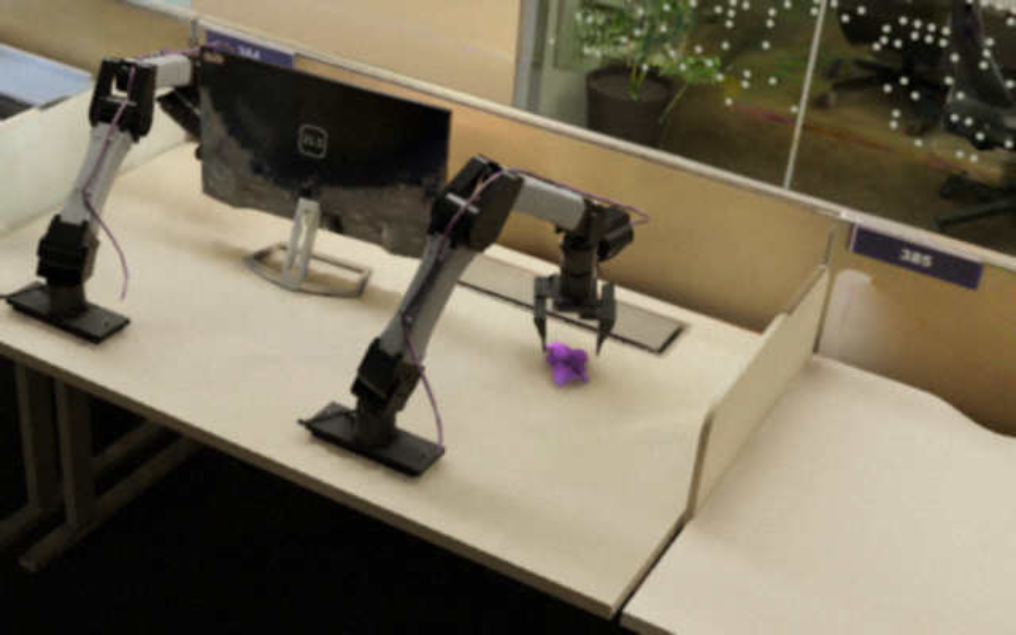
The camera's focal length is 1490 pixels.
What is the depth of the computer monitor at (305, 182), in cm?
269.2
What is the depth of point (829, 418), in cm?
245.9
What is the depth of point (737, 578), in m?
2.093
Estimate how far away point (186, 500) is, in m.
3.284
